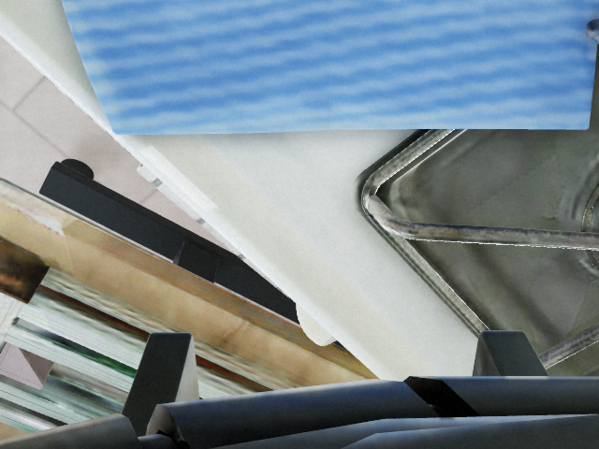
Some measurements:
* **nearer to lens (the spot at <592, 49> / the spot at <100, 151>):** spot at <592, 49>
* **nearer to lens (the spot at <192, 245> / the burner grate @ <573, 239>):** burner grate @ <573, 239>
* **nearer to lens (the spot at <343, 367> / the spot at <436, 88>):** spot at <436, 88>
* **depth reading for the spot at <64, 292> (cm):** 40
